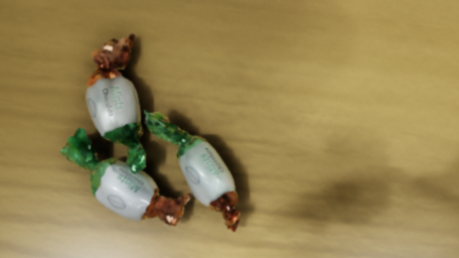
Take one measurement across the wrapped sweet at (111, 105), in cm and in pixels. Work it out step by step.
Actual span: about 1.9 cm
Edge pixels: (87, 108), (138, 103)
Apparent span = sqrt((138 - 87)^2 + (108 - 103)^2) = 51 px
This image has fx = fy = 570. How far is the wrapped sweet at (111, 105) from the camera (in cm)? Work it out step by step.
Depth = focal length * actual span / apparent span = 570 * 1.9 / 51 = 21.2 cm
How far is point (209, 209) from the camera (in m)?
0.239
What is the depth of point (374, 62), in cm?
24.6
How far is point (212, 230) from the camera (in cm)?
23.8
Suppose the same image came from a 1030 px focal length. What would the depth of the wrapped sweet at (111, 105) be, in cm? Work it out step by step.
Depth = focal length * actual span / apparent span = 1030 * 1.9 / 51 = 38.4 cm
